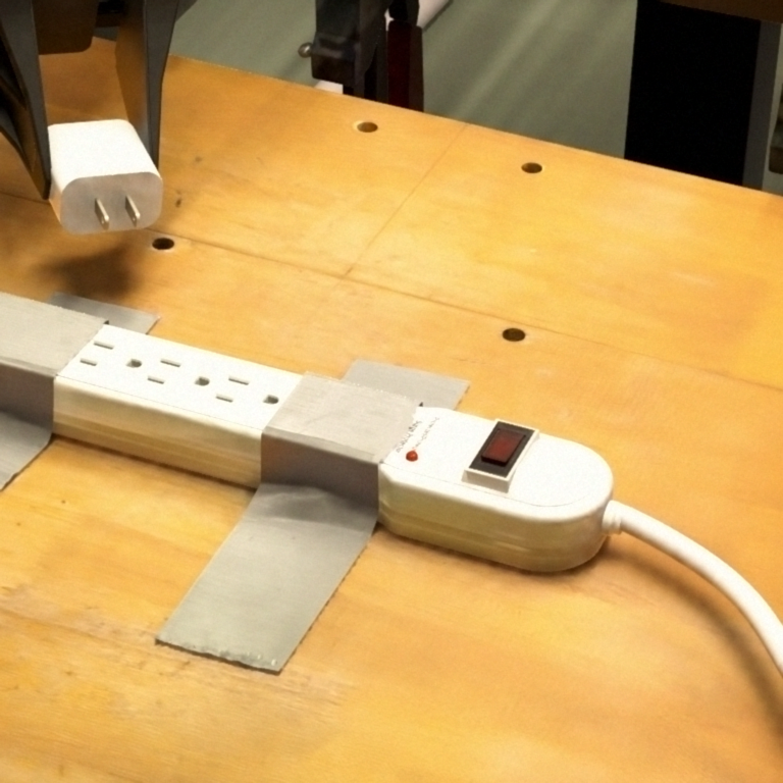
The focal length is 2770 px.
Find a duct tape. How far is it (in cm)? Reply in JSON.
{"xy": [244, 609], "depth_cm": 97.5}
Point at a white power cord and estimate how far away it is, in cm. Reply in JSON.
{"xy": [741, 598], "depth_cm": 95.3}
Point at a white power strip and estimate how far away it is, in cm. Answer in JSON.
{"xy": [441, 452], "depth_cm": 100.8}
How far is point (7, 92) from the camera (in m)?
1.13
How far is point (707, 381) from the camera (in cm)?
109.9
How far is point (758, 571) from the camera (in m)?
1.00
